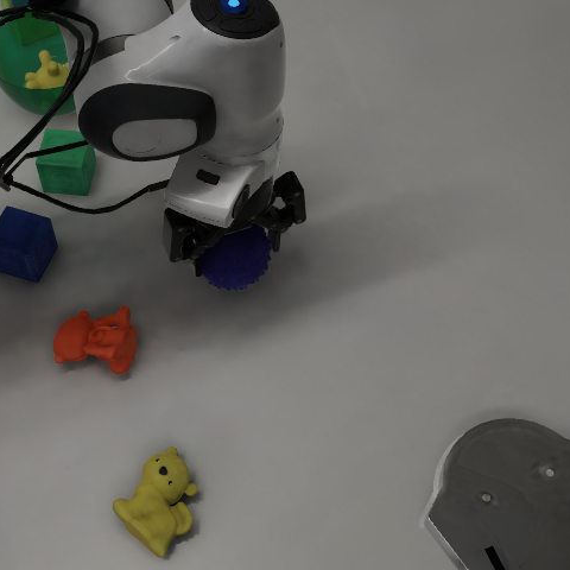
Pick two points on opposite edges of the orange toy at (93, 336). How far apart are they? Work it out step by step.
Physical size ≈ 8.3 cm
Opposite edges: (55, 334), (136, 340)
Apparent size = √((136 - 55)² + (340 - 334)²) = 81 px
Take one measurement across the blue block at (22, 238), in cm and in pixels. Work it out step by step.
Physical size ≈ 7.4 cm
Opposite edges: (12, 275), (30, 212)
Apparent size = √((30 - 12)² + (275 - 212)²) = 66 px
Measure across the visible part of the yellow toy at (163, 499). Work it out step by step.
Physical size ≈ 7.8 cm
Opposite edges: (131, 534), (189, 472)
Apparent size = √((189 - 131)² + (534 - 472)²) = 85 px
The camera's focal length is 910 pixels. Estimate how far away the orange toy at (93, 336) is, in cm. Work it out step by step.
Depth = focal length · physical size / apparent size = 910 · 8.3 / 81 = 93.2 cm
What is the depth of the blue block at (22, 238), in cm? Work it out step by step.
Depth = focal length · physical size / apparent size = 910 · 7.4 / 66 = 102.0 cm
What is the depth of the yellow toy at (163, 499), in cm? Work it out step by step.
Depth = focal length · physical size / apparent size = 910 · 7.8 / 85 = 83.5 cm
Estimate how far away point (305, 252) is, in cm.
104.2
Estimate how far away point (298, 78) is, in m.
1.192
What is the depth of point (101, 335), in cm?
93.0
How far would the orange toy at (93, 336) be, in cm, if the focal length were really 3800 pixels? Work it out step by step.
Depth = focal length · physical size / apparent size = 3800 · 8.3 / 81 = 389.4 cm
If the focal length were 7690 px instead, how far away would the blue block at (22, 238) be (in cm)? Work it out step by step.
Depth = focal length · physical size / apparent size = 7690 · 7.4 / 66 = 862.2 cm
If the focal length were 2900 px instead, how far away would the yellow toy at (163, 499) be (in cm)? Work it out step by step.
Depth = focal length · physical size / apparent size = 2900 · 7.8 / 85 = 266.1 cm
